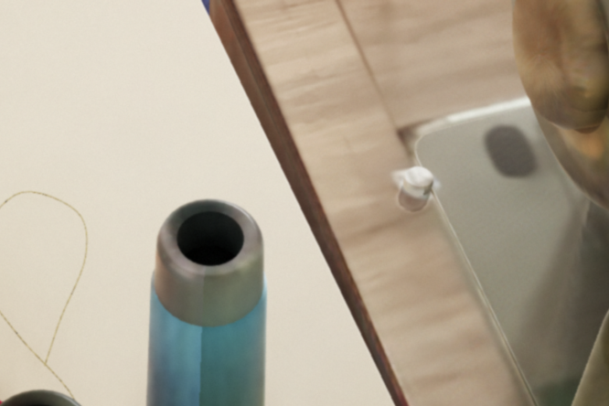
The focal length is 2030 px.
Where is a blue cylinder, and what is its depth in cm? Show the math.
Pixel: (223, 325)
Edge pixels: (148, 345), (265, 349)
Apparent size = sqrt((265 - 148)**2 + (349 - 345)**2) = 117 px
True size ~ 3.9 cm
Depth = focal length * true size / apparent size = 2030 * 3.9 / 117 = 67.7 cm
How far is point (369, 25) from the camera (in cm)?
94.7
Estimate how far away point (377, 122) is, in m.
0.914
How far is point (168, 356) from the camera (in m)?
0.669
